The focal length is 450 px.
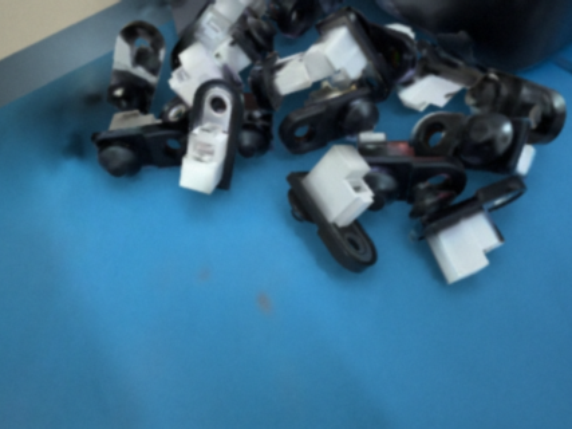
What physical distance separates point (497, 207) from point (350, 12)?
0.097 meters

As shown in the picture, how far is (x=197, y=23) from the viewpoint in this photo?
0.749 ft

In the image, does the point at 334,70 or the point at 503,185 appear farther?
the point at 334,70

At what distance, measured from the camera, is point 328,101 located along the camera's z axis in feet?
0.616

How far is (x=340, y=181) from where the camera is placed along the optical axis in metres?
0.159

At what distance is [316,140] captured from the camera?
19.5cm

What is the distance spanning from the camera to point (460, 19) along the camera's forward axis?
204 millimetres

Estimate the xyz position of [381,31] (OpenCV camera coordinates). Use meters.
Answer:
(0.041, -0.080, 0.197)

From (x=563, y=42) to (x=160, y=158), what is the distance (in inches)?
7.42

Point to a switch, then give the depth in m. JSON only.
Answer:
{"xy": [334, 47], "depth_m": 0.183}

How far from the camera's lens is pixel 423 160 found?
0.167 meters

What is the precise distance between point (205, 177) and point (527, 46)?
5.87 inches

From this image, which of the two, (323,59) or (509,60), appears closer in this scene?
(323,59)

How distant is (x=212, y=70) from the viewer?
19.4cm

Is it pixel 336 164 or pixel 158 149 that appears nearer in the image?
pixel 336 164

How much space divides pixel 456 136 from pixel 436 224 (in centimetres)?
4.0

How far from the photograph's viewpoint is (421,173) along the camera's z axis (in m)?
0.169

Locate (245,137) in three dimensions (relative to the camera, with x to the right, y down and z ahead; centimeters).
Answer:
(-1.7, -3.2, 18.6)
